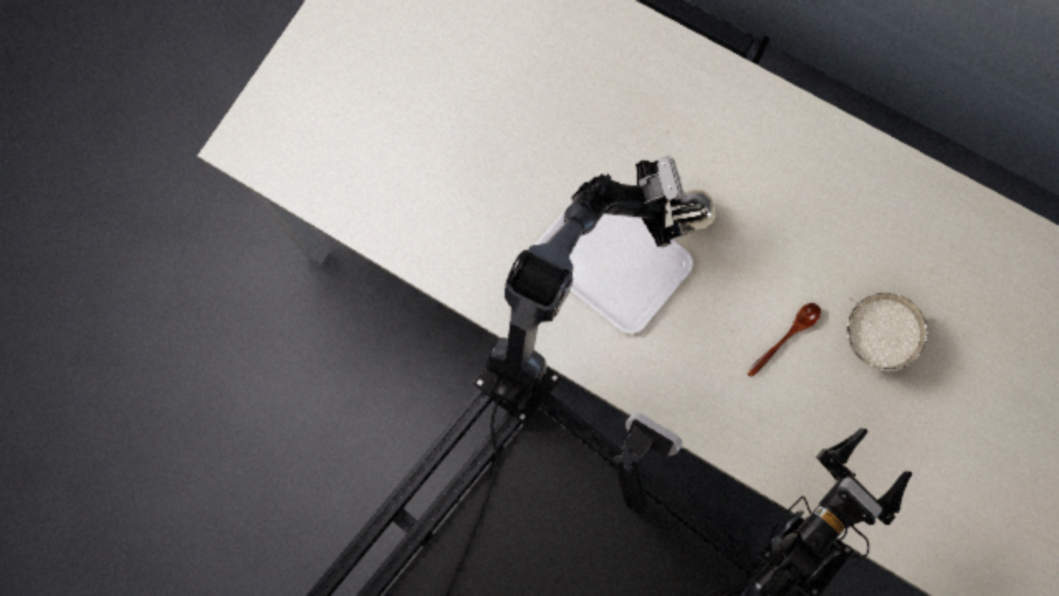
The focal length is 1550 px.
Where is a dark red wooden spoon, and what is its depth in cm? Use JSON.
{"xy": [811, 310], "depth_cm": 285.4}
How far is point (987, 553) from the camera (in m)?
2.722
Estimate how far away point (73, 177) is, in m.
3.878
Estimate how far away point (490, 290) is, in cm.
293.0
